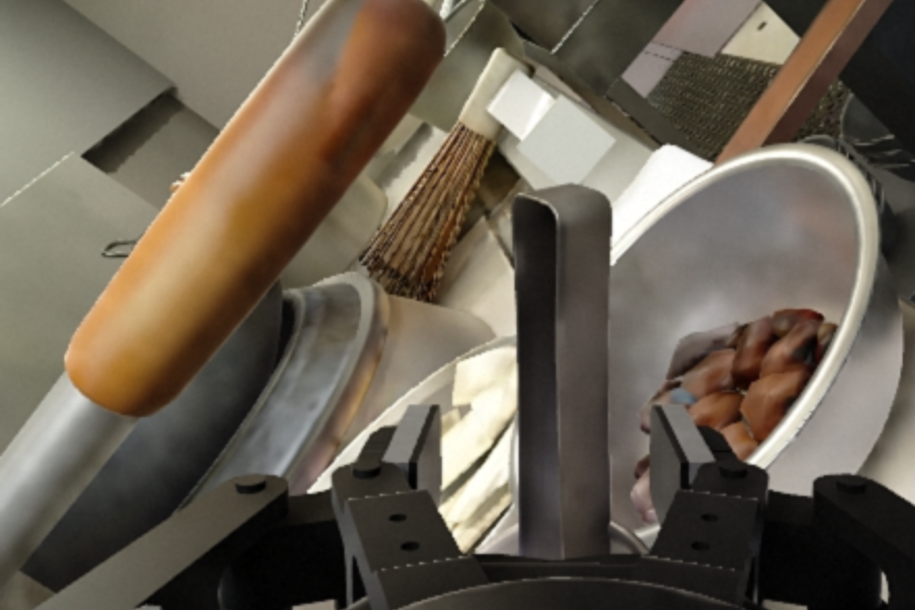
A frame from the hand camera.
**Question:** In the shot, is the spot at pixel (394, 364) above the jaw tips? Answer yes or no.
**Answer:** Yes.

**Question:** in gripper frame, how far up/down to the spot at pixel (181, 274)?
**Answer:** Move 3.5 centimeters up.

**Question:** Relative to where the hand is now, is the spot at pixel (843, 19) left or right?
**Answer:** Right, judging by the image.

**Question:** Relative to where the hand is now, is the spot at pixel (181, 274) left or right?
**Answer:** Left, judging by the image.

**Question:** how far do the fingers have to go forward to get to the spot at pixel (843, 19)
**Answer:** That'd be 23.6 centimeters.

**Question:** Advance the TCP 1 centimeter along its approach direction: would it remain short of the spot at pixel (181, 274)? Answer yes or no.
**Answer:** yes

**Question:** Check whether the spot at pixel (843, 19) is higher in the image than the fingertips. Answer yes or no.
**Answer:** Yes.

